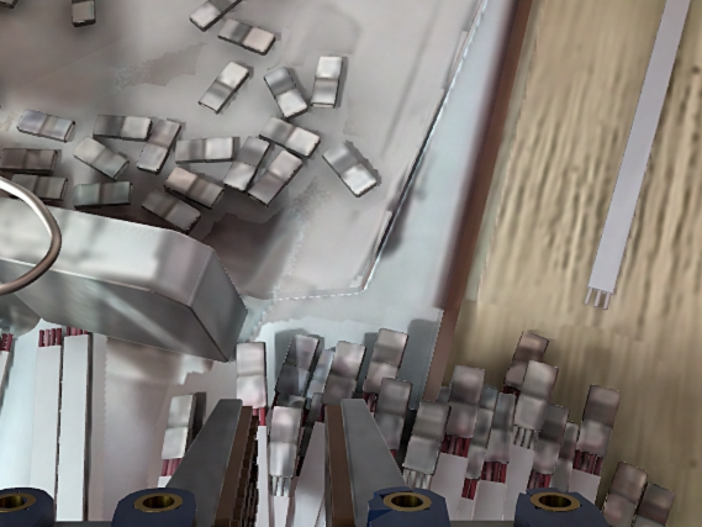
Measure the straight-line distance from the white flat cable seen at (48,442) to the spot at pixel (339,58). Report lengths in centimeters.
12.4 centimeters.
What is the true 3D distance from the spot at pixel (273,38) to the spot at pixel (143,91) (centimeters)?
3.9 centimeters.
Estimate the true distance between the spot at pixel (123,42) and the spot at pixel (571,451). Report lengths in centimeters.
16.5 centimeters.
What's the straight distance from the spot at pixel (278,518) over to the spot at pixel (333,104) (centimeters)?
10.9 centimeters.
How much more depth does the spot at pixel (333,104) have than the spot at pixel (571,451) (centimeters)?
4.3 centimeters.
I want to know how far the white flat cable seen at (48,442) is from the camera. Report lengths in centimeters.
22.0 centimeters.
